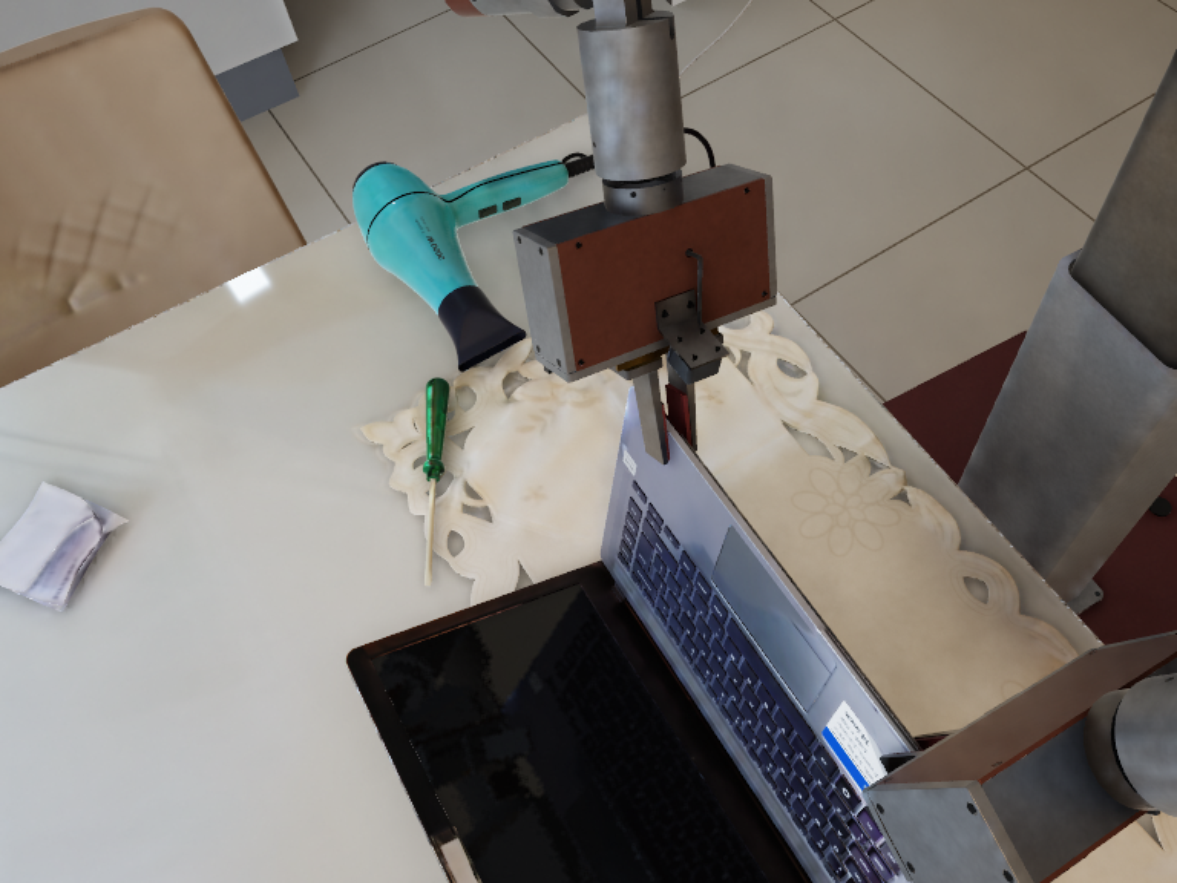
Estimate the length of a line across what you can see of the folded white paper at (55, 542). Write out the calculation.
Physical size ≈ 9.8 cm
Edges: (19, 594), (86, 500)
Size in the image = √((86 - 19)² + (594 - 500)²) = 115 px
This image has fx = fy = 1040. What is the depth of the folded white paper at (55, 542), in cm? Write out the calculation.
Distance = focal length · physical size / size in the image = 1040 · 9.8 / 115 = 88.6 cm
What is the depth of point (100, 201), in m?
1.172
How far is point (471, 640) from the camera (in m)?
0.795
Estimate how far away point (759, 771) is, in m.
0.741
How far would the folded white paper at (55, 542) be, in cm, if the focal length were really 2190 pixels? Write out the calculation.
Distance = focal length · physical size / size in the image = 2190 · 9.8 / 115 = 186.6 cm
